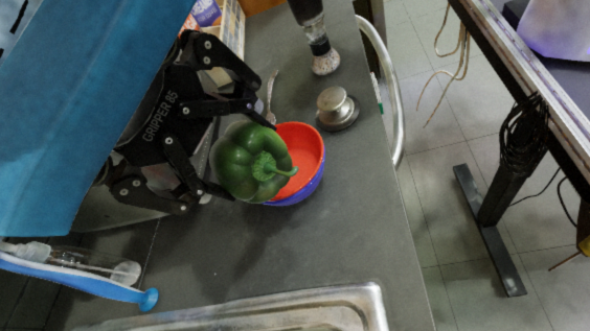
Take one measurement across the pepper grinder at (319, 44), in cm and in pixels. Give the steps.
True span ≈ 9.0 cm
Opposite edges: (312, 24), (329, 73)
Span in pixels = √((329 - 312)² + (73 - 24)²) = 52 px
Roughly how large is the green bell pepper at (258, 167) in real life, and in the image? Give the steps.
True span ≈ 7.8 cm
Opposite edges: (222, 135), (281, 188)
Span in pixels = √((281 - 222)² + (188 - 135)²) = 79 px
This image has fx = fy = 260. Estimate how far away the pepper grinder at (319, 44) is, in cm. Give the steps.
Distance = focal length · true span / span in pixels = 260 · 9.0 / 52 = 45.0 cm
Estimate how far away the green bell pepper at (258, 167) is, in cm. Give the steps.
Distance = focal length · true span / span in pixels = 260 · 7.8 / 79 = 25.7 cm
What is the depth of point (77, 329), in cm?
40.7
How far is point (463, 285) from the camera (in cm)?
103.7
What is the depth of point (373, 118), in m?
0.435
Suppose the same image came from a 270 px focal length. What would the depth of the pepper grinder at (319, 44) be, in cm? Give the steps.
Distance = focal length · true span / span in pixels = 270 · 9.0 / 52 = 46.7 cm
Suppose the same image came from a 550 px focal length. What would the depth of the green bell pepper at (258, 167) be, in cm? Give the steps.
Distance = focal length · true span / span in pixels = 550 · 7.8 / 79 = 54.3 cm
